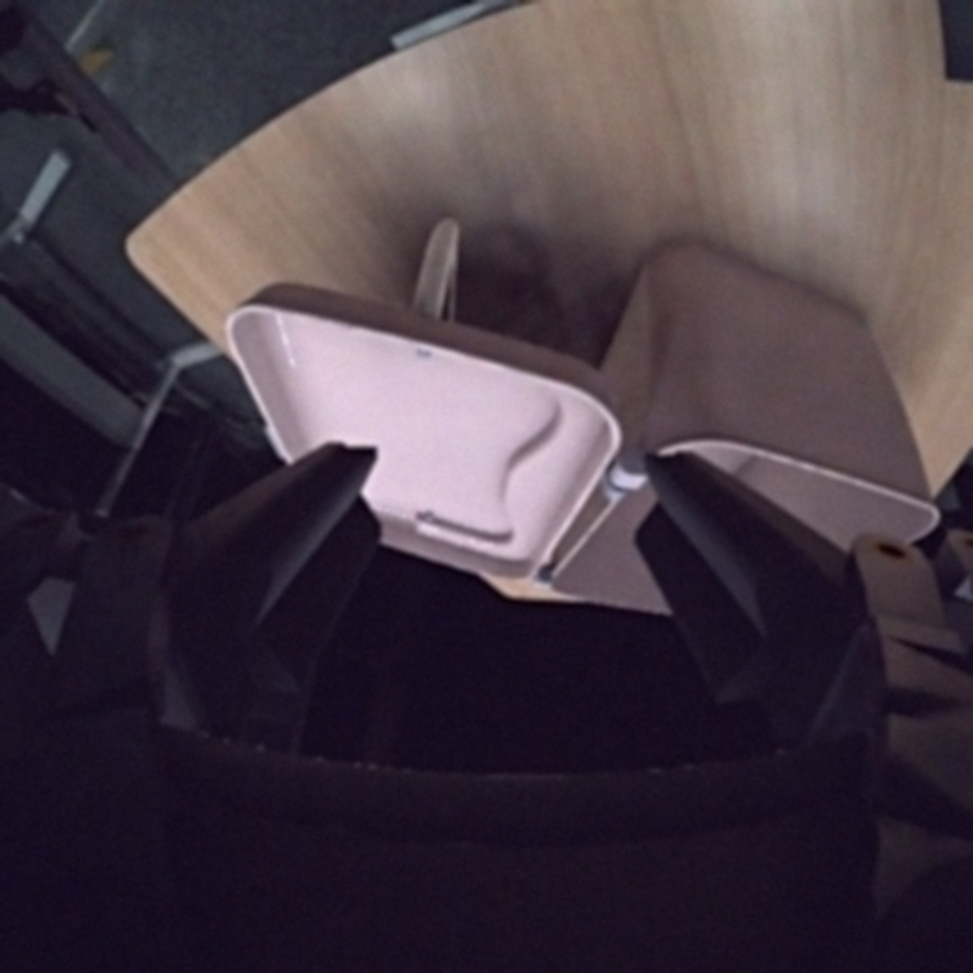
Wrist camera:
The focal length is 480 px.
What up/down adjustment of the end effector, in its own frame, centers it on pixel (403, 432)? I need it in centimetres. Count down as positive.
1.6
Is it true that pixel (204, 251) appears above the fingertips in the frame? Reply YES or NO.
YES
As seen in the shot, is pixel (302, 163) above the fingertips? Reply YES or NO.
YES
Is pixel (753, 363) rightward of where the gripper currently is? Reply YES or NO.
YES
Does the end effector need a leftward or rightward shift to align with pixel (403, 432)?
left
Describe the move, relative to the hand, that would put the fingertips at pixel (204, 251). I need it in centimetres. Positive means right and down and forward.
[-19.3, -9.9, 17.1]
